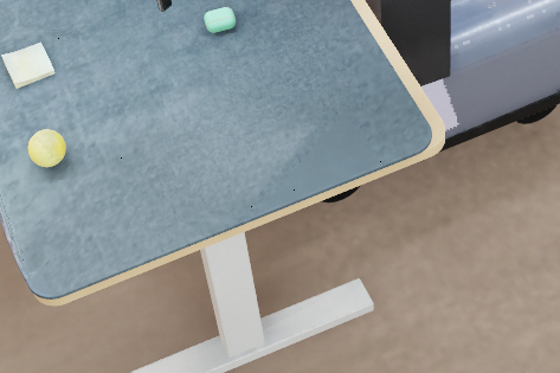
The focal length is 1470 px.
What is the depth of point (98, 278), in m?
2.312
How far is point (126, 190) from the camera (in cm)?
241.3
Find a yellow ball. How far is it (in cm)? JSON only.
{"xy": [49, 150], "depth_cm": 242.0}
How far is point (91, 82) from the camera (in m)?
2.570
